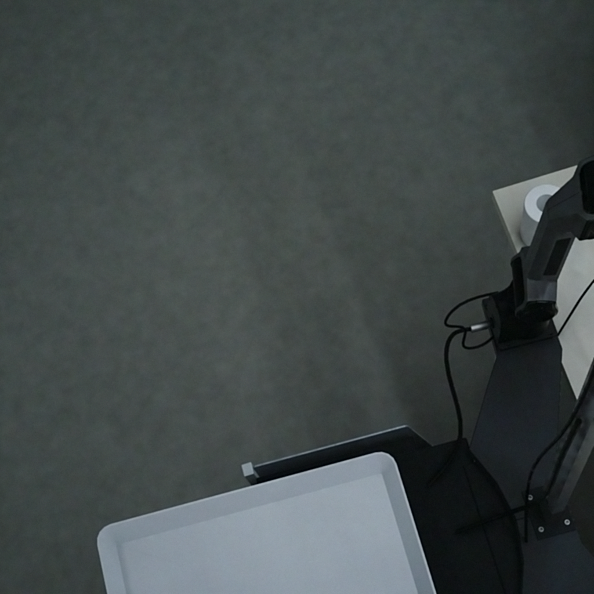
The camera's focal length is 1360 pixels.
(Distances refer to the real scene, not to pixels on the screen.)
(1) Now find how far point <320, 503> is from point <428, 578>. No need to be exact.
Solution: 0.2 m
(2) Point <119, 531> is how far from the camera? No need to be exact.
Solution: 2.0 m
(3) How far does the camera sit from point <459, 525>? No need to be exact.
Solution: 2.0 m
